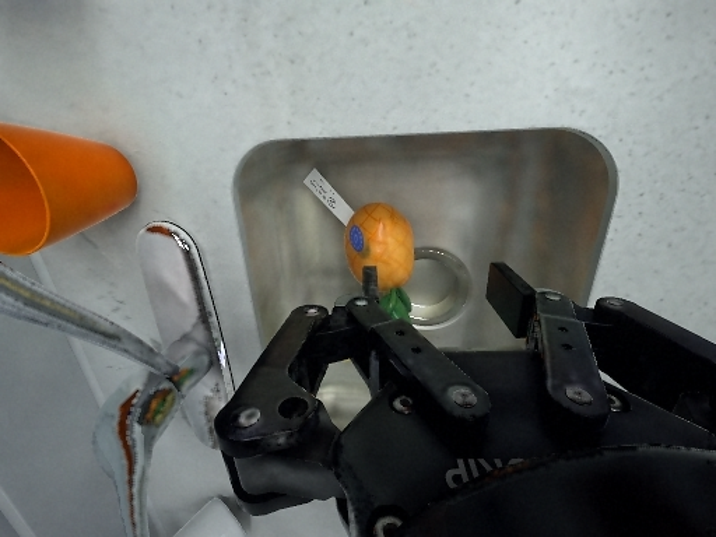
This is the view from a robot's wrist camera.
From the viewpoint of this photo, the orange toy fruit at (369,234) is 31 cm away.
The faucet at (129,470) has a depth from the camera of 18 cm.
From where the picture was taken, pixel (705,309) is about 22 cm away.
